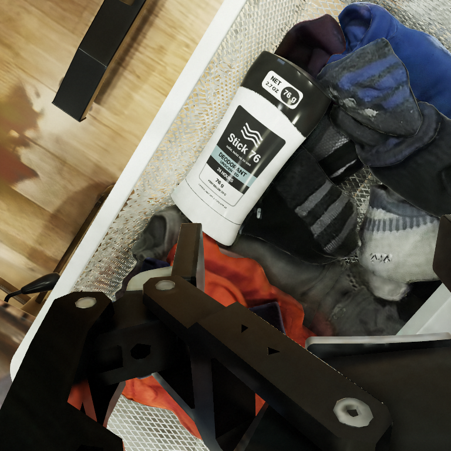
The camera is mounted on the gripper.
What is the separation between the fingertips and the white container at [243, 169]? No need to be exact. roughly 0.20 m
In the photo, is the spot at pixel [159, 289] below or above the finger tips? below
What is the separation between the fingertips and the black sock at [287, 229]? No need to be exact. roughly 0.21 m
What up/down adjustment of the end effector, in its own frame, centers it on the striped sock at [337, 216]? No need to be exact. down: 0.07 m
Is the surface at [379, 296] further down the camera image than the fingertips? yes
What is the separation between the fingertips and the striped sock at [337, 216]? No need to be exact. roughly 0.20 m
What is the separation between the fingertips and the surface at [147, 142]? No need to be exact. roughly 0.17 m
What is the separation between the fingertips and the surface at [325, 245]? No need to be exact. roughly 0.21 m
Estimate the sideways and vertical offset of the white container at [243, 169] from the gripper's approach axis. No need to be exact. left: 0.01 m and down: 0.04 m
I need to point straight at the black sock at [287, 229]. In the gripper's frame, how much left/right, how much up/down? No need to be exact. right: 0.02 m and down: 0.09 m
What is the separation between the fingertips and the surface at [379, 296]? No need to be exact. roughly 0.27 m
